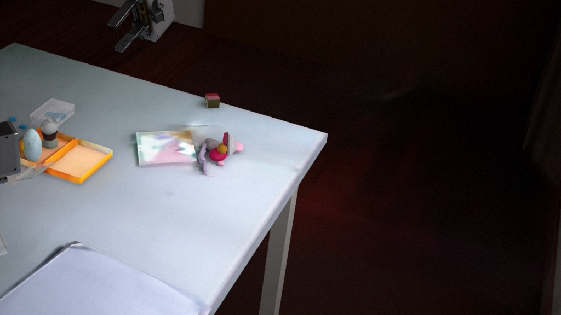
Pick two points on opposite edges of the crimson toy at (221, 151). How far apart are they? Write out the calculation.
Physical size ~ 6.9 cm
Opposite edges: (214, 161), (233, 136)
Apparent size = sqrt((233 - 214)**2 + (161 - 136)**2) = 31 px
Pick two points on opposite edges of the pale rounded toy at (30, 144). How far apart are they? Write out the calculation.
Physical size ~ 4.2 cm
Opposite edges: (20, 144), (41, 144)
Apparent size = 41 - 20 = 21 px
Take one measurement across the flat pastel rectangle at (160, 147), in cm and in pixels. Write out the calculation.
Physical size ~ 12.6 cm
Opposite edges: (137, 149), (193, 146)
Apparent size = sqrt((193 - 137)**2 + (149 - 146)**2) = 56 px
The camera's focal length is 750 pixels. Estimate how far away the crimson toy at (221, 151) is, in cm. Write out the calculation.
Depth = focal length * physical size / apparent size = 750 * 6.9 / 31 = 166.9 cm
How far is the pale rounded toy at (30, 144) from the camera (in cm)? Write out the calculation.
Depth = focal length * physical size / apparent size = 750 * 4.2 / 21 = 150.0 cm
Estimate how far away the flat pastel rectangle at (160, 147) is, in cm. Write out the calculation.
Depth = focal length * physical size / apparent size = 750 * 12.6 / 56 = 168.8 cm
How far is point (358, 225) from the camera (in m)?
2.77
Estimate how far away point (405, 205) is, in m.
2.91
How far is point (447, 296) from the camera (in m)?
2.50
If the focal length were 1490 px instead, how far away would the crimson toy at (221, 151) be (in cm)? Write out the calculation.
Depth = focal length * physical size / apparent size = 1490 * 6.9 / 31 = 331.6 cm
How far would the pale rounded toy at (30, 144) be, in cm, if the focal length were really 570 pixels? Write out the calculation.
Depth = focal length * physical size / apparent size = 570 * 4.2 / 21 = 114.0 cm
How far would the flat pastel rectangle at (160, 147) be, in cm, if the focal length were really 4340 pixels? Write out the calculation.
Depth = focal length * physical size / apparent size = 4340 * 12.6 / 56 = 976.5 cm
